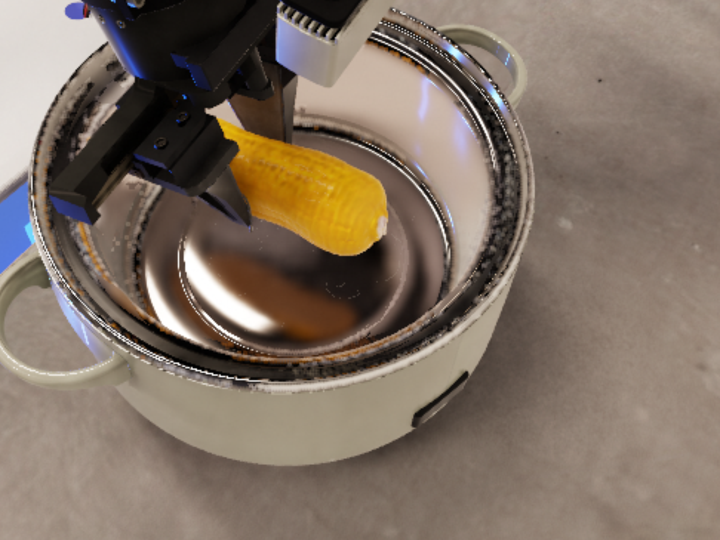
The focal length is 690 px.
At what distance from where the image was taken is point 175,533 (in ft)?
1.22

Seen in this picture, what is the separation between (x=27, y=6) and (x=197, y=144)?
382 mm

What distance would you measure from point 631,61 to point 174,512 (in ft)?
1.61

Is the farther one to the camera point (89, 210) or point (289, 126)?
point (289, 126)

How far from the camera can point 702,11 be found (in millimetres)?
611

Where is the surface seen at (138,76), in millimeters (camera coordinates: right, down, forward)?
(-82, -72, 261)

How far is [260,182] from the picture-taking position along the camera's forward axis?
0.32 meters

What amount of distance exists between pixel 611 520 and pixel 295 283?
227mm

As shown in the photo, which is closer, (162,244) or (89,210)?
(89,210)

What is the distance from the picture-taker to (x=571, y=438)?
40.9 cm

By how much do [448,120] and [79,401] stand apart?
0.875 feet

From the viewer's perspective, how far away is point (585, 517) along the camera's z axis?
38.6cm

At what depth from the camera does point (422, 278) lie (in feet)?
1.33

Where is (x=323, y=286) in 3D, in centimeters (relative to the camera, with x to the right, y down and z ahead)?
(-2.1, 0.9, 39.4)

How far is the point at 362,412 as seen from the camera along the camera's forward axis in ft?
1.01

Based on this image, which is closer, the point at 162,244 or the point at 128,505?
the point at 128,505

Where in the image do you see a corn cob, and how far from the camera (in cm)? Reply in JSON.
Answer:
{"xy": [261, 166], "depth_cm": 31.7}

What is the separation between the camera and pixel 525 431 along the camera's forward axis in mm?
410
